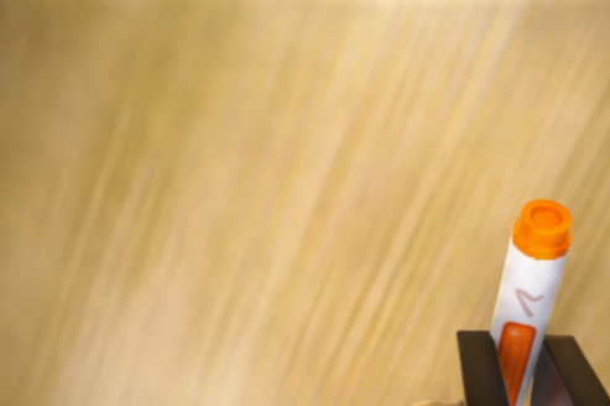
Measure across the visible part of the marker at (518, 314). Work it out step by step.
Physical span ~ 1.0 cm
Endpoints: (494, 308), (549, 322)
Span in pixels = sqrt((549 - 494)**2 + (322 - 308)**2) = 57 px
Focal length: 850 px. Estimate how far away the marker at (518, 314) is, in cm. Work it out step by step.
Depth = focal length * physical span / span in pixels = 850 * 1.0 / 57 = 14.9 cm
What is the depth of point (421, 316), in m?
0.266
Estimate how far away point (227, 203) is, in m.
0.257
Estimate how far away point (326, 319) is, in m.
0.268
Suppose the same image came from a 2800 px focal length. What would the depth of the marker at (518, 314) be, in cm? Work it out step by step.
Depth = focal length * physical span / span in pixels = 2800 * 1.0 / 57 = 49.1 cm
